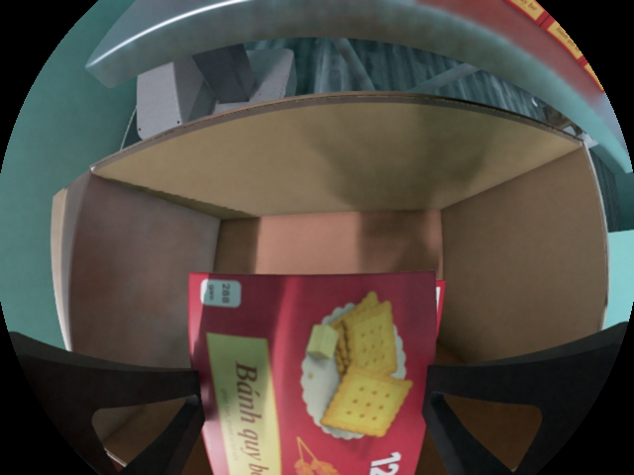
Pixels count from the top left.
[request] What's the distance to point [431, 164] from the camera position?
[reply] roughly 17.5 centimeters
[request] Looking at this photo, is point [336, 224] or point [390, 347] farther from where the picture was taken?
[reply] point [336, 224]
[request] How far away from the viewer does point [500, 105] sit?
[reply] roughly 93.9 centimeters
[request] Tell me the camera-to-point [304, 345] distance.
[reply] roughly 6.6 centimeters
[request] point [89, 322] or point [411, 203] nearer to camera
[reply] point [89, 322]
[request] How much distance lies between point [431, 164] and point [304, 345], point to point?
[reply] roughly 18.3 centimeters
